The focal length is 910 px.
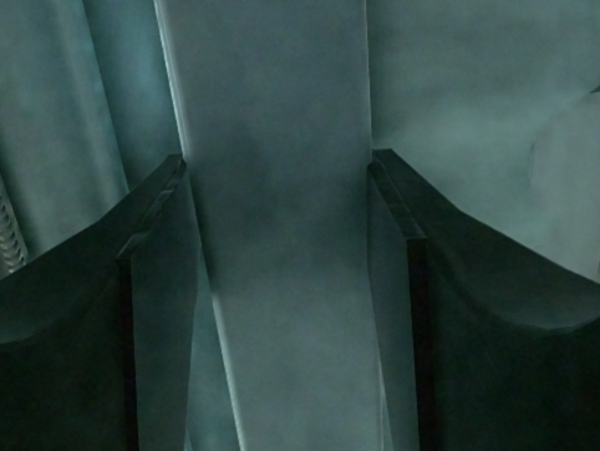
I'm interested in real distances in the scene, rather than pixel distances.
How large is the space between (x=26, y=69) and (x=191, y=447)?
0.099 meters

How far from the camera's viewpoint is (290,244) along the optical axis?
0.468 ft

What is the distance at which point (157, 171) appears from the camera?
5.35 inches

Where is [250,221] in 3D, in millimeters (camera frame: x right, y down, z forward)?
(-7, -1, 139)

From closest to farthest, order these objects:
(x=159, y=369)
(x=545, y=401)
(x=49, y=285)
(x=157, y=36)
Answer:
(x=545, y=401) → (x=49, y=285) → (x=159, y=369) → (x=157, y=36)

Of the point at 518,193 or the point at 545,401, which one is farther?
the point at 518,193

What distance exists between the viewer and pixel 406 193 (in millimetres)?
120

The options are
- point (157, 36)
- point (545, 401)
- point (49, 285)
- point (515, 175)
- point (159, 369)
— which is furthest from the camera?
point (515, 175)

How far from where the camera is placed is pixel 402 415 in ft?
0.390

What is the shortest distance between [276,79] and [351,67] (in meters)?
0.011

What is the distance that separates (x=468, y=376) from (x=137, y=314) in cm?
3.8

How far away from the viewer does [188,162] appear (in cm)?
13.1

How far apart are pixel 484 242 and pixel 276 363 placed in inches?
2.65

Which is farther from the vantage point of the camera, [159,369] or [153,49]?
[153,49]

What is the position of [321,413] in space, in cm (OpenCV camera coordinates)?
(0.4, 3.5, 16.9)

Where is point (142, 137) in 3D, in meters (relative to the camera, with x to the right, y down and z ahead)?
(-0.026, -0.014, 0.149)

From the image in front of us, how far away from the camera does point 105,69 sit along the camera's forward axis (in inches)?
5.53

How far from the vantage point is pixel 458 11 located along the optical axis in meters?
0.147

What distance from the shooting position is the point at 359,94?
128 mm

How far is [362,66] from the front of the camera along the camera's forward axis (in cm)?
12.6

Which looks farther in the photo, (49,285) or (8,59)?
(8,59)

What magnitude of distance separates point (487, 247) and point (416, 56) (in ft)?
0.198

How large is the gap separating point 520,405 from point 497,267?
2.8cm
